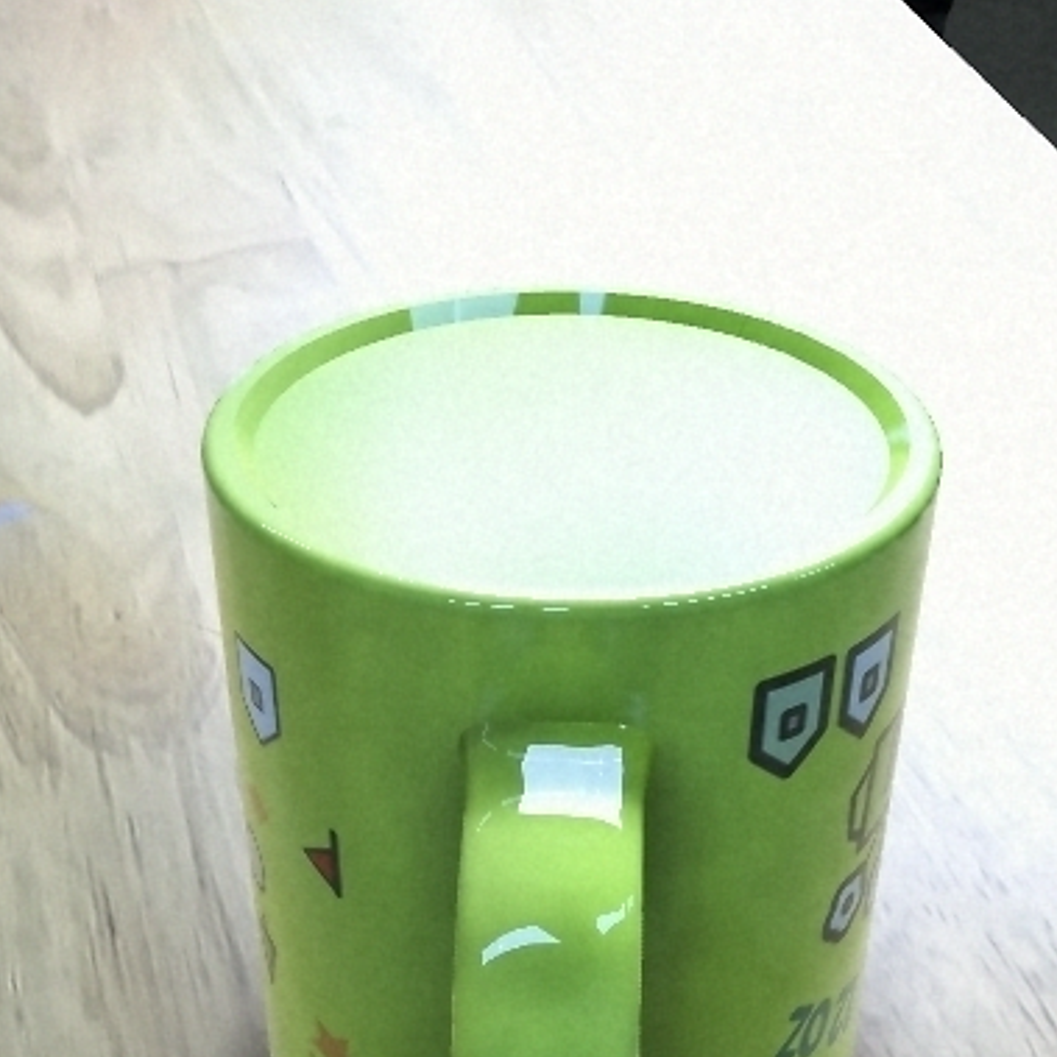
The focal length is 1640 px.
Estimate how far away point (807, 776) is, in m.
0.18
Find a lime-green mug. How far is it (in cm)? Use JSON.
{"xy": [679, 550], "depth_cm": 16.8}
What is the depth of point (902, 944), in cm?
26.5
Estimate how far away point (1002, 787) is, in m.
0.29
